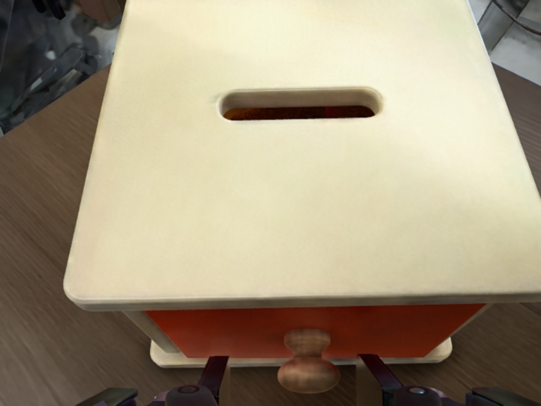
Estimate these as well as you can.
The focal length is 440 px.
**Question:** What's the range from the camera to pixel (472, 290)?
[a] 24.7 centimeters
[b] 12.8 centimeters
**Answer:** [b] 12.8 centimeters

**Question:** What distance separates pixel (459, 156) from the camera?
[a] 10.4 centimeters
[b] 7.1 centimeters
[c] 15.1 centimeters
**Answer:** [c] 15.1 centimeters

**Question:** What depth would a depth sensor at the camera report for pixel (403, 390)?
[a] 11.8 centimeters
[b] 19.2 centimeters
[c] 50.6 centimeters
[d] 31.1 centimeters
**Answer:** [a] 11.8 centimeters

